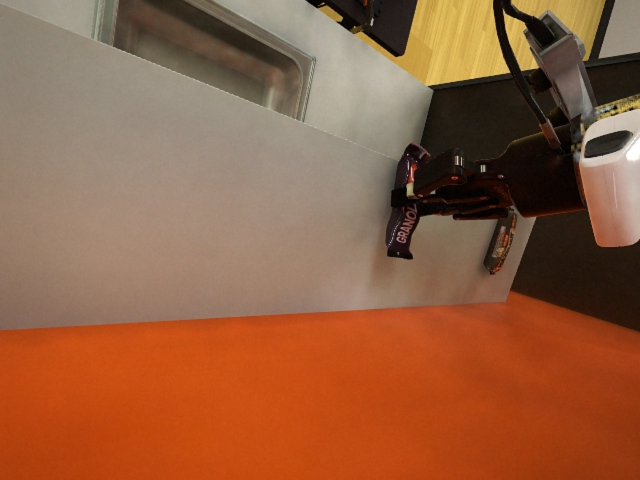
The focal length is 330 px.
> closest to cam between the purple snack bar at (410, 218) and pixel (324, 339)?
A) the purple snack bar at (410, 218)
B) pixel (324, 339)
B) pixel (324, 339)
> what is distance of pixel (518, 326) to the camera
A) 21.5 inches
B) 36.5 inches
A) 21.5 inches
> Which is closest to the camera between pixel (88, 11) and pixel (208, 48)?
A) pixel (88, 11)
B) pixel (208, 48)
A) pixel (88, 11)
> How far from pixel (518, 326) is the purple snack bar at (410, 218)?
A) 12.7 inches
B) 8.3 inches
A) 12.7 inches
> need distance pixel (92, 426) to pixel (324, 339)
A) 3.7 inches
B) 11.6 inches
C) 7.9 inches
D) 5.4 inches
C) 7.9 inches
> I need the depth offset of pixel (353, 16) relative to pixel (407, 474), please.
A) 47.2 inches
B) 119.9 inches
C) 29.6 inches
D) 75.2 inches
C) 29.6 inches
